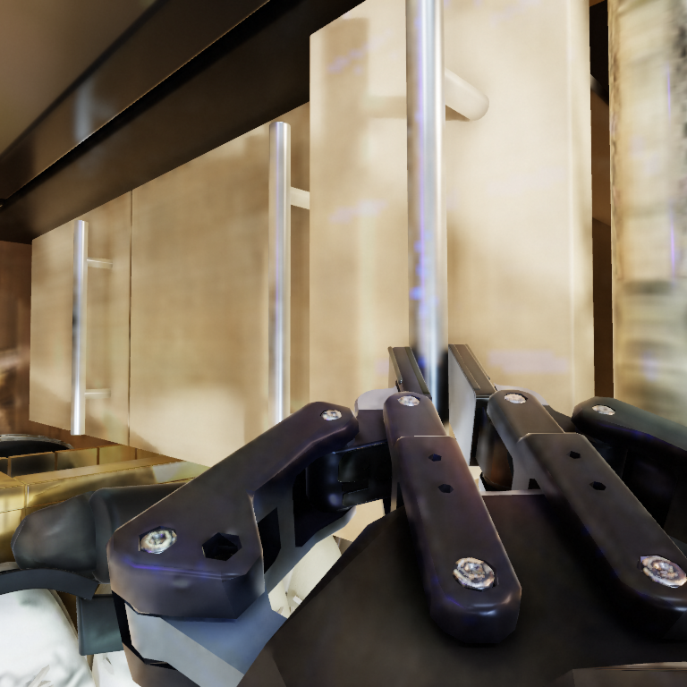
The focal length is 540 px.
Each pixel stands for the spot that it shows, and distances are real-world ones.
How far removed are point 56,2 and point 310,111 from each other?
22.6 cm

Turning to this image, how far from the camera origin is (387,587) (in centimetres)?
7.7

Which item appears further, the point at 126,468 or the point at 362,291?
the point at 126,468

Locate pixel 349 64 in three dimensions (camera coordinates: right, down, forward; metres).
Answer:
(0.003, -0.123, 0.237)

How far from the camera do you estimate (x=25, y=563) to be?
0.339 m

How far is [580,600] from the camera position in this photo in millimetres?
74

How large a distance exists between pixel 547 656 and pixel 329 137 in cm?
22.5

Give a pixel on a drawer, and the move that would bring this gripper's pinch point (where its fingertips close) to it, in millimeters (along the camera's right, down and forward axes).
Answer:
[63, 302], offset (-344, -56, 437)

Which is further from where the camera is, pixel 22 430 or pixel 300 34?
pixel 22 430

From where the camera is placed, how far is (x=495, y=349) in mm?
185

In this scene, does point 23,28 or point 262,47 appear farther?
point 23,28

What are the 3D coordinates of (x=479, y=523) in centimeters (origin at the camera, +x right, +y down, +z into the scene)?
(2.0, 2.7, 7.9)

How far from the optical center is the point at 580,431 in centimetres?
11.9

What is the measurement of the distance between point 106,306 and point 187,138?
0.209 m

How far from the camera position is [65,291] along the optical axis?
1.985ft

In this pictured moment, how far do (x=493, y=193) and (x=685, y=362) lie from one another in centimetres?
8.1

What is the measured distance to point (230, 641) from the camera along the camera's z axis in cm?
7.5

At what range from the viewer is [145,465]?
445mm
